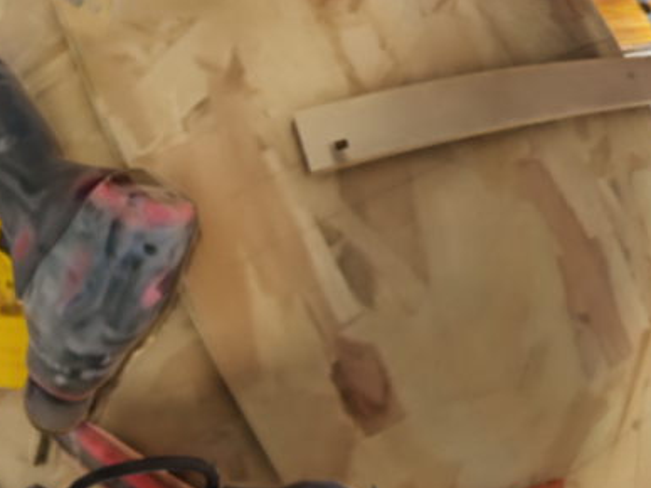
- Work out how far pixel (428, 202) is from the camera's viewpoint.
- Approximately 22.0cm.
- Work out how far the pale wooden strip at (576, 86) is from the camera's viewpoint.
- Approximately 21.5cm.
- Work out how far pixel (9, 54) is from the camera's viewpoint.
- Approximately 22.0cm.
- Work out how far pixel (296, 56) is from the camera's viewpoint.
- Approximately 21.9cm.
